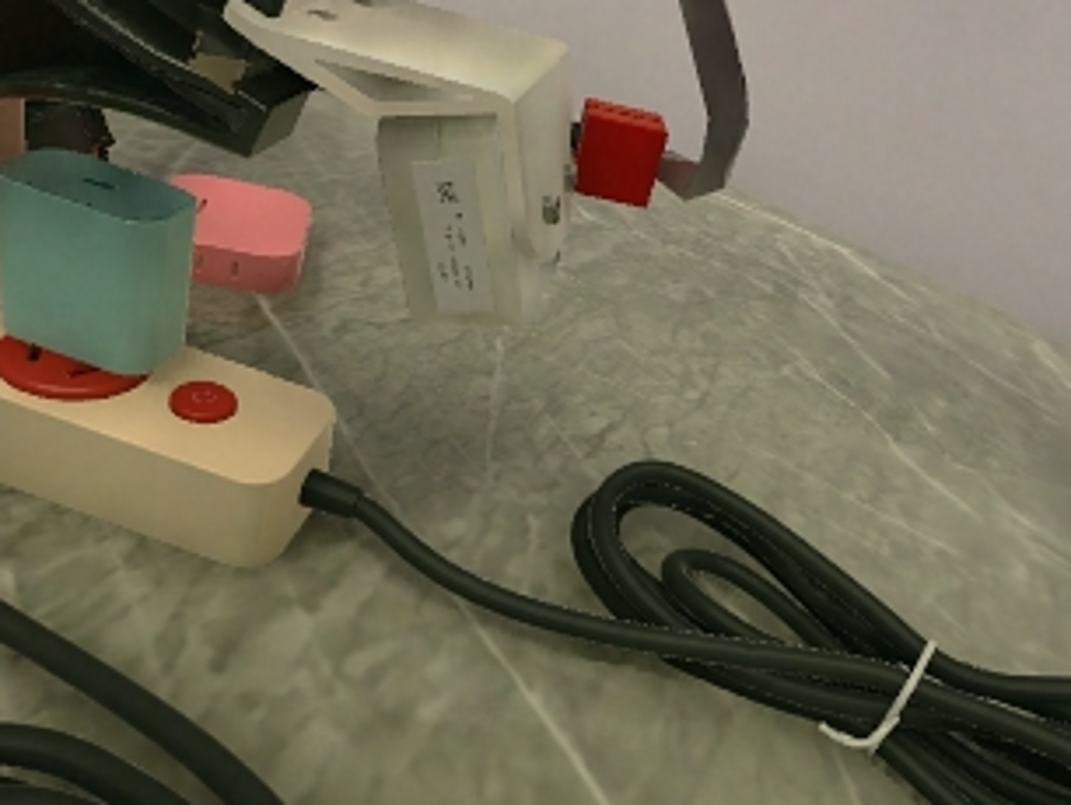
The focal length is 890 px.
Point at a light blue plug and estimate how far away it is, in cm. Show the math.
Location: (78, 211)
Opposite edges: (78, 360), (98, 161)
Apparent size = √((98 - 78)² + (360 - 161)²) = 200 px
Real size ≈ 4.9 cm
Depth = focal length × real size / apparent size = 890 × 4.9 / 200 = 21.8 cm
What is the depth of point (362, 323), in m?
0.341
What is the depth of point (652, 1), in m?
0.680
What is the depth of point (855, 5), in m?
0.604
